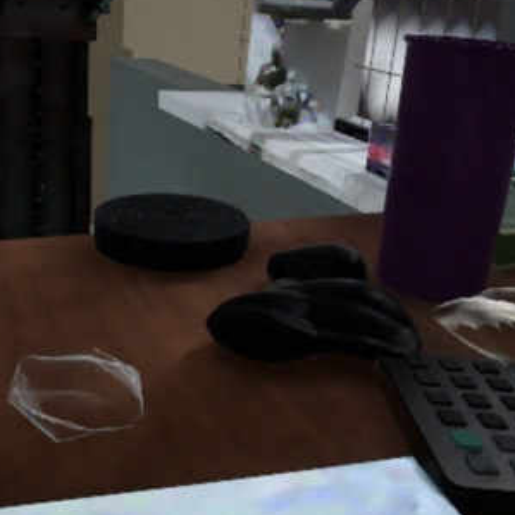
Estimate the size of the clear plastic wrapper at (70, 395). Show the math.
Actual span ≈ 5.6 cm
Endpoints: (12, 403), (141, 387)
Apparent span = √((141 − 12)² + (403 − 387)²) = 130 px
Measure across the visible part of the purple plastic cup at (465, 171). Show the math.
Actual span ≈ 7.9 cm
Endpoints: (391, 162), (513, 177)
Apparent span = √((513 − 391)² + (177 − 162)²) = 123 px
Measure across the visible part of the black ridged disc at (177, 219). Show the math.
Actual span ≈ 11.7 cm
Endpoints: (94, 213), (251, 226)
Apparent span = √((251 − 94)² + (226 − 213)²) = 158 px
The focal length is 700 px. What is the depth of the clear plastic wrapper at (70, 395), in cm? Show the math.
Depth = focal length × actual span ÷ apparent span = 700 × 5.6 ÷ 130 = 30.2 cm
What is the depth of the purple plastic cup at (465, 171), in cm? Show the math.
Depth = focal length × actual span ÷ apparent span = 700 × 7.9 ÷ 123 = 45.0 cm
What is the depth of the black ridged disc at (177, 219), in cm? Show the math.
Depth = focal length × actual span ÷ apparent span = 700 × 11.7 ÷ 158 = 51.8 cm
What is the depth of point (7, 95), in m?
0.974
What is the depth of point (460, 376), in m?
0.353
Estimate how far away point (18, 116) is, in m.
0.989
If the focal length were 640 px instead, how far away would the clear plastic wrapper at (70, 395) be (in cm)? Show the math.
Depth = focal length × actual span ÷ apparent span = 640 × 5.6 ÷ 130 = 27.6 cm
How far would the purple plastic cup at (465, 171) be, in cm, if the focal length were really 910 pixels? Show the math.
Depth = focal length × actual span ÷ apparent span = 910 × 7.9 ÷ 123 = 58.4 cm
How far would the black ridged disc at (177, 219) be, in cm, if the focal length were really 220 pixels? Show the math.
Depth = focal length × actual span ÷ apparent span = 220 × 11.7 ÷ 158 = 16.3 cm
